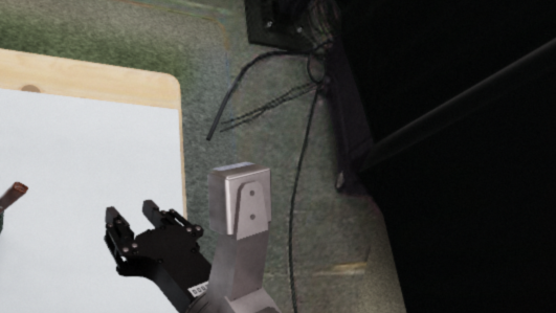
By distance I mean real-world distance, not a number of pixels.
> Straight-line distance, the spot at pixel column 143, row 115 to the spot at pixel column 240, row 233?
547 mm
> Compute the norm of the vector from the spot at pixel column 46, row 189 to the spot at pixel column 97, row 172.
81 mm
> Distance of the spot at pixel column 143, row 115 from the lens?
842 mm
> What's the depth of the spot at pixel column 140, row 170 in this frame?
803 mm
